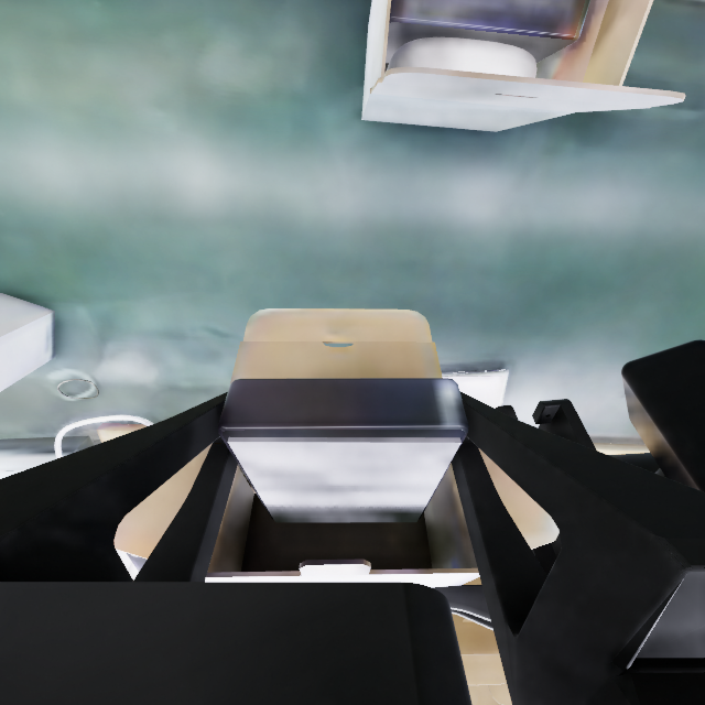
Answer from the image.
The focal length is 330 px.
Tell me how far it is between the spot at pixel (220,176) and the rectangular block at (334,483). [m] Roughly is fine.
about 0.26 meters
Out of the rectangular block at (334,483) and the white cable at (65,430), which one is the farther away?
the white cable
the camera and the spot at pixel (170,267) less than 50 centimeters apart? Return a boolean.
true
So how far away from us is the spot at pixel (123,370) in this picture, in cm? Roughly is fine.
about 36 centimeters
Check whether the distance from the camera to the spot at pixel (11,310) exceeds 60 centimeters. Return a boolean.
false
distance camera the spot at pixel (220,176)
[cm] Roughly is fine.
about 27 centimeters
